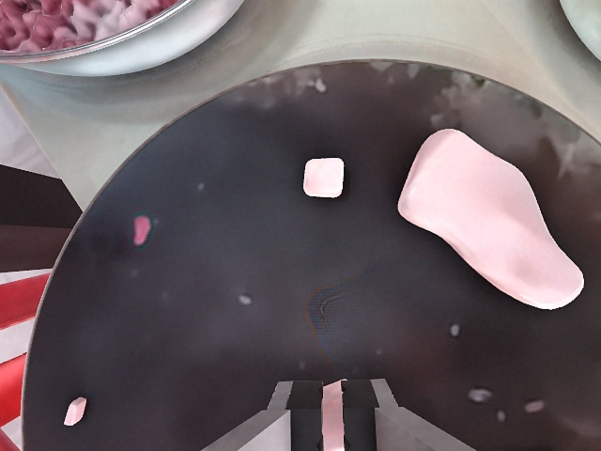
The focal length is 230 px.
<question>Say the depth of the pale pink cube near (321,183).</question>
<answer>3.8in</answer>
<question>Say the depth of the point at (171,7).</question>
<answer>4.5in</answer>
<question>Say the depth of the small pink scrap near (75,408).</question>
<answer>4.3in</answer>
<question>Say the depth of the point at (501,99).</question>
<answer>4.0in</answer>
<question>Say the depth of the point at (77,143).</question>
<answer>6.7in</answer>
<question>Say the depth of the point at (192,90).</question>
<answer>6.4in</answer>
